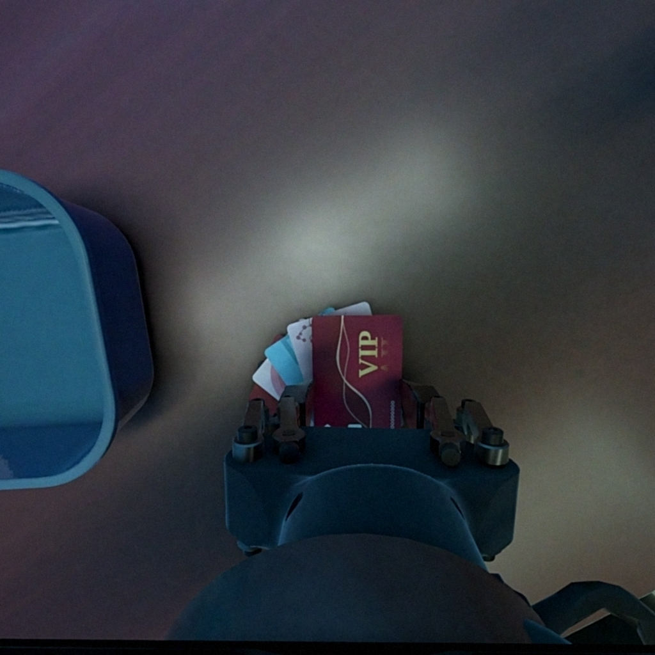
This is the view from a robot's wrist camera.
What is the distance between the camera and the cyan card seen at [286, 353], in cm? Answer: 25.3
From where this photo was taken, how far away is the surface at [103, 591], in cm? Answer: 30.3
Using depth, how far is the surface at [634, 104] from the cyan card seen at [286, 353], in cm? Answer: 25.5
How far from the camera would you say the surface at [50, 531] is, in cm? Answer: 29.6
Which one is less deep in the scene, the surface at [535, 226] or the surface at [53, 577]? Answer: surface at [535, 226]
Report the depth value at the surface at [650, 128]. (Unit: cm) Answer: 23.0
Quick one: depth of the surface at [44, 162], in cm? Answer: 25.0
